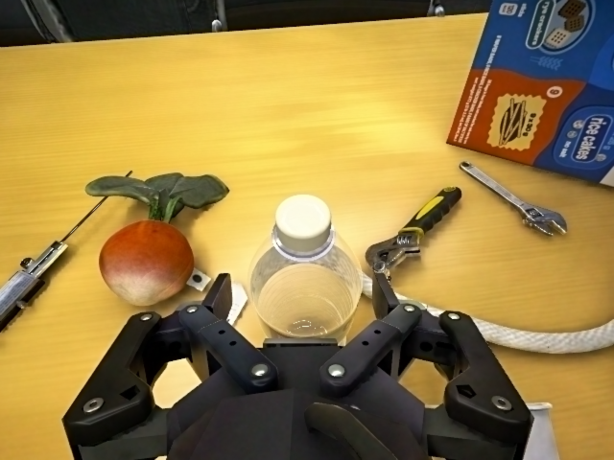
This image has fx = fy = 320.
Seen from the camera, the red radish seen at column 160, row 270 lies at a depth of 11 in.
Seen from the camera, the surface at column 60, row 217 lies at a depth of 16 in.
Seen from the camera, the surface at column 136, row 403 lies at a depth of 4 in.
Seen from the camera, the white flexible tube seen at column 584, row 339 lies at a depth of 11 in.
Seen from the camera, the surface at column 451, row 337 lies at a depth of 5 in.
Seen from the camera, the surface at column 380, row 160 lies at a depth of 18 in.
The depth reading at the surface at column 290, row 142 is 19 in.
